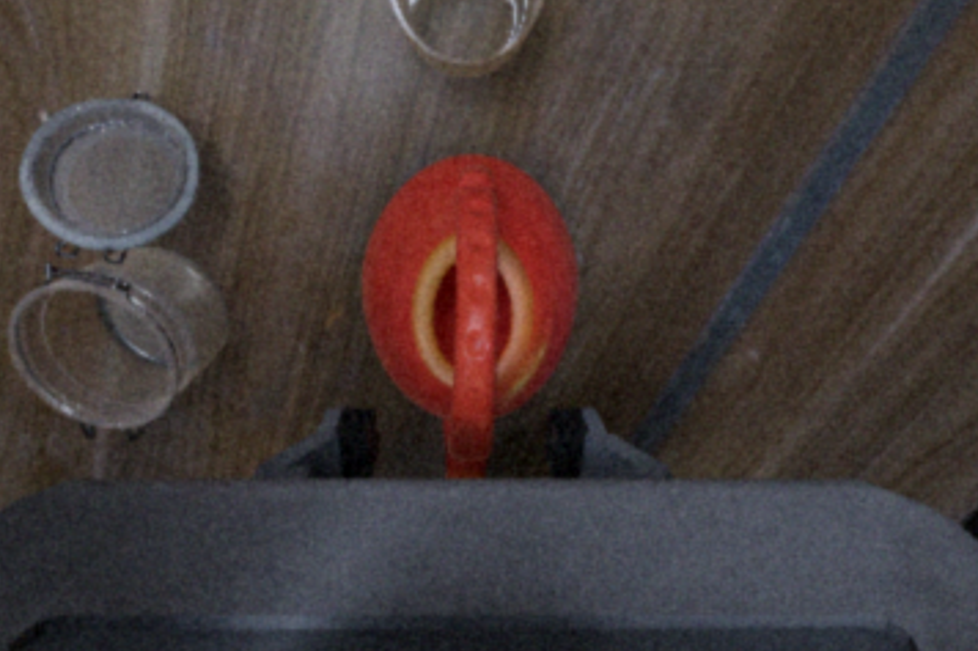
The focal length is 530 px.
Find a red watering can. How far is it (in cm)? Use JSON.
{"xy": [484, 328], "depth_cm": 18.5}
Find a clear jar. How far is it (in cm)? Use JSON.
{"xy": [135, 363], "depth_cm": 33.8}
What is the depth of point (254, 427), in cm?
37.3
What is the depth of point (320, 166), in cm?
29.3
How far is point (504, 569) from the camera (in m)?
0.097
